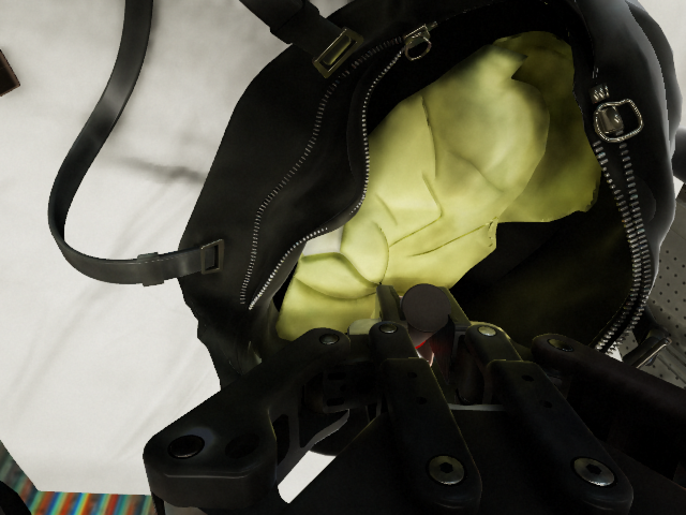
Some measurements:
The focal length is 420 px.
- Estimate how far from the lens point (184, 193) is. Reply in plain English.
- About 0.328 m.
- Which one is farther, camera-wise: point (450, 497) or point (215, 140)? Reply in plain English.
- It would be point (215, 140).
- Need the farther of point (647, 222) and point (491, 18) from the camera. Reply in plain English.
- Point (491, 18), it's more distant.
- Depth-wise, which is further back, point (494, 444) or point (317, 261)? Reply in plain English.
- That's point (317, 261).
